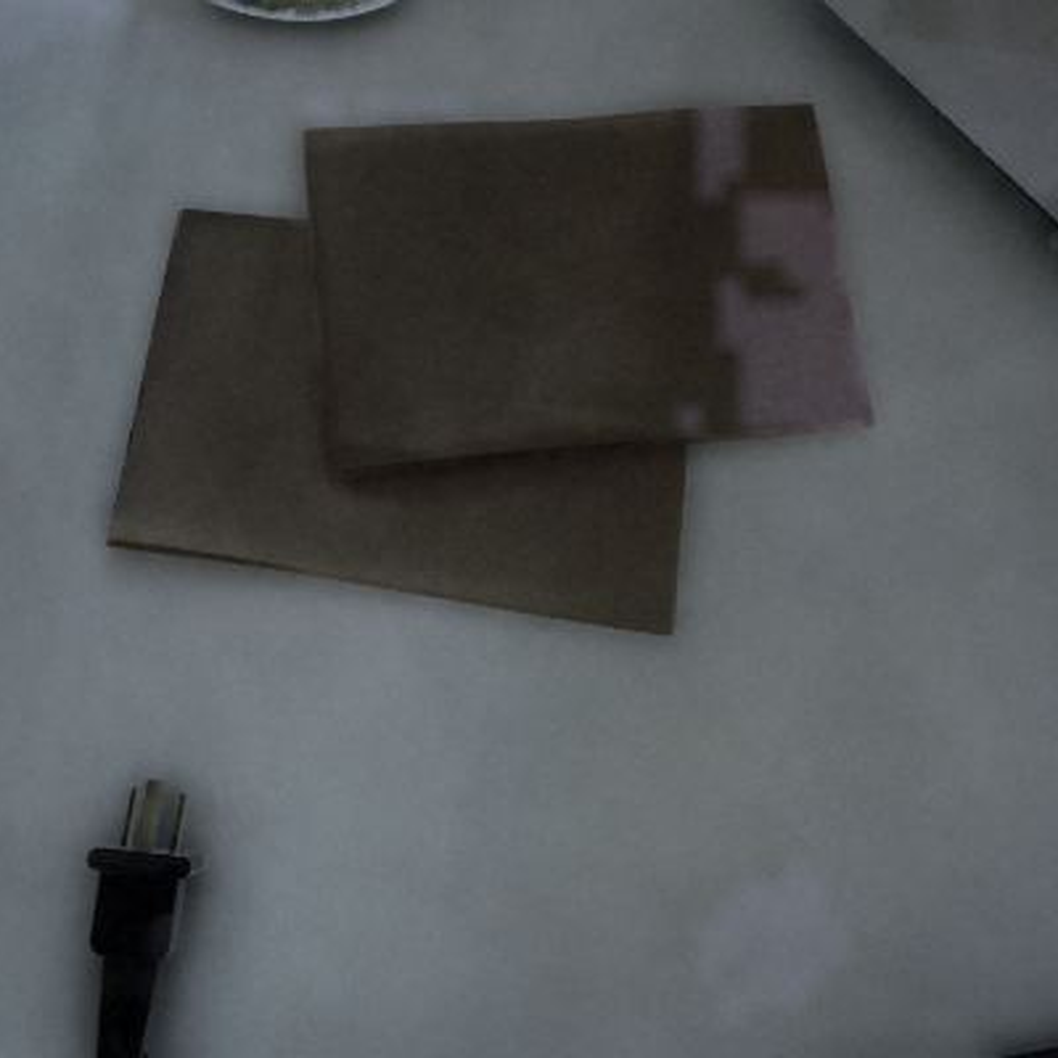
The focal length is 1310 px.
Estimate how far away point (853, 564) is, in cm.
40.6
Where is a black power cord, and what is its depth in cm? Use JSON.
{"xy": [146, 895], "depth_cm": 34.6}
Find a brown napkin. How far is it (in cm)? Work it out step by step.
Position in the image: (480, 342)
Opposite edges: (320, 303), (841, 254)
Apparent span = √((841 − 320)² + (303 − 254)²) = 523 px
Physical span ≈ 16.3 cm
Distance from the camera = focal length × physical span / apparent span = 1310 × 16.3 / 523 = 40.8 cm
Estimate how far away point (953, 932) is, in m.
0.393
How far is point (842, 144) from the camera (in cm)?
42.7
